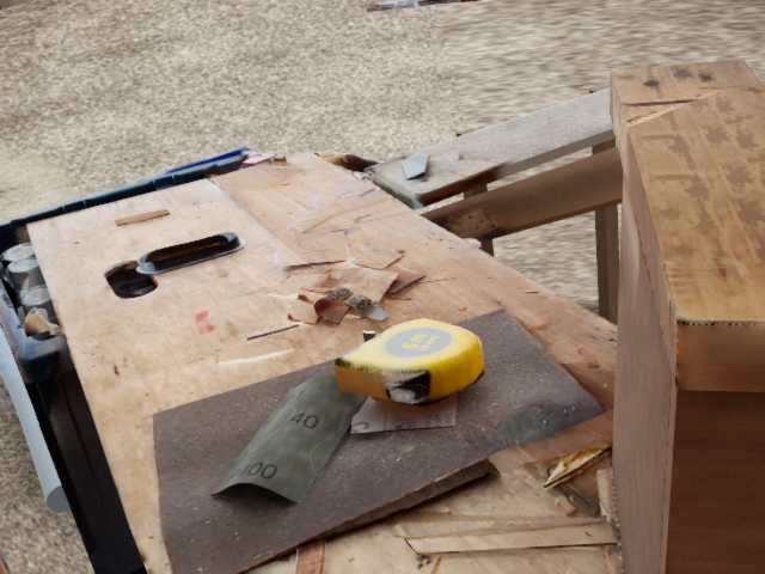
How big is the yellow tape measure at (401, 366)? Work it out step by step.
Actual size ~ 9.8 cm
Edge pixels: (337, 382), (481, 348)
Size in the image = sqrt((481 - 337)**2 + (382 - 348)**2) = 148 px
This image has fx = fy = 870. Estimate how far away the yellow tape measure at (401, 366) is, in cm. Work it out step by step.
Distance from the camera = focal length * actual size / size in the image = 870 * 9.8 / 148 = 57.6 cm
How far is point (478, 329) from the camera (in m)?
0.67
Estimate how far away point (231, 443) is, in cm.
58.9
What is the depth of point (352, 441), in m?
0.56
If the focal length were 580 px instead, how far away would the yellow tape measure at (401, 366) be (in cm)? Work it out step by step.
Distance from the camera = focal length * actual size / size in the image = 580 * 9.8 / 148 = 38.4 cm
